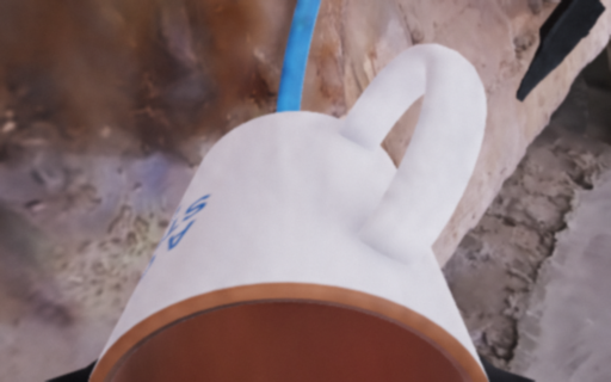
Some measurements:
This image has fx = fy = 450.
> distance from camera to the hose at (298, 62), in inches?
It's 14.0 inches away.
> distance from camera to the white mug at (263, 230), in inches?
It's 3.5 inches away.
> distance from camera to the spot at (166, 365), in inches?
It's 5.0 inches away.
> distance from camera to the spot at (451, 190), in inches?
It's 3.4 inches away.
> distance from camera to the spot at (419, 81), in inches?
It's 4.8 inches away.
